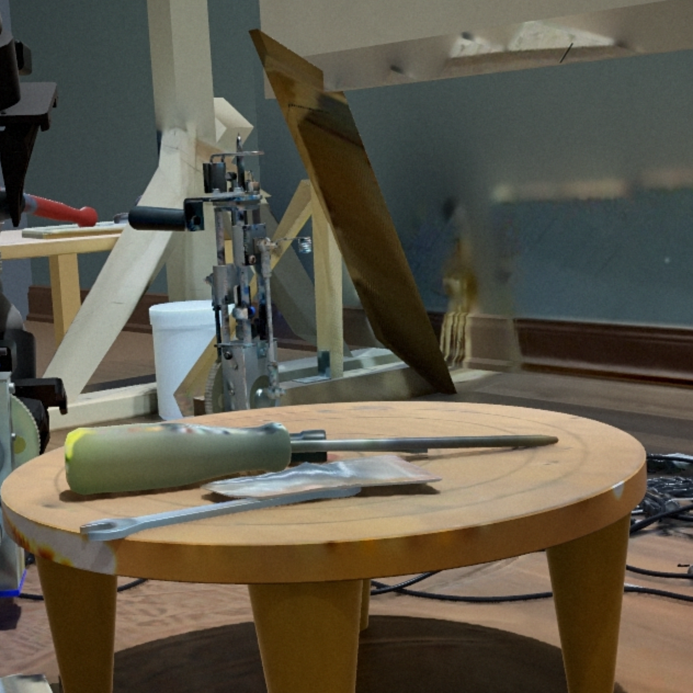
How much distance lies between the red rod at 64,215 and the black cable at 477,599, point to point?
A: 2160 millimetres
B: 1059 millimetres
C: 519 millimetres
D: 254 millimetres

B

Which would the camera see as farther away: the green handled screwdriver at 112,472 or the red rod at 64,215?
A: the green handled screwdriver
B: the red rod

B

What distance is the silver open-end wrench at 90,529 from the camera at?
A: 607 millimetres
B: 881 millimetres

A

Would you say the black cable at 477,599 or the tall metallic machine at 247,368 is farther from the camera?
A: the tall metallic machine
B: the black cable

A

From the viewpoint of this shot, is the spot at 67,298 under 1000 millimetres away?
A: Yes
B: No

B

Can you tell how far the spot at 677,517 is from the camera?
A: 3321 millimetres
B: 1107 millimetres
C: 1917 millimetres

B

